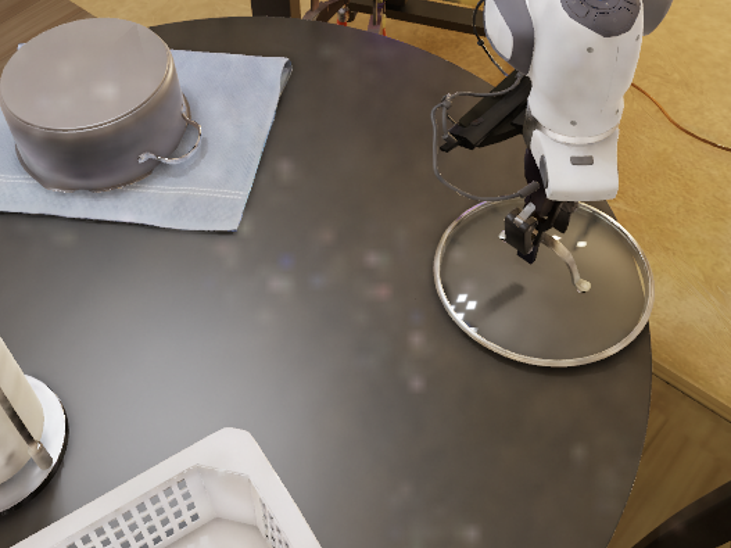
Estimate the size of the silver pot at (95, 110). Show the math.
Physical size ≈ 23.0 cm
Opposite edges: (14, 137), (176, 72)
Size in pixels = √((176 - 14)² + (137 - 72)²) = 175 px
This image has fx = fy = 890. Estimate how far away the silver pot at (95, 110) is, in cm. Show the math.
Distance from the camera = focal length × physical size / size in pixels = 890 × 23.0 / 175 = 117.0 cm
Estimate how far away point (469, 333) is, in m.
1.00
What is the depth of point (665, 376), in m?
1.77
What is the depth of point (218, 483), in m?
0.84
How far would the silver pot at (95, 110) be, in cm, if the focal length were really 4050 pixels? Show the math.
Distance from the camera = focal length × physical size / size in pixels = 4050 × 23.0 / 175 = 532.3 cm
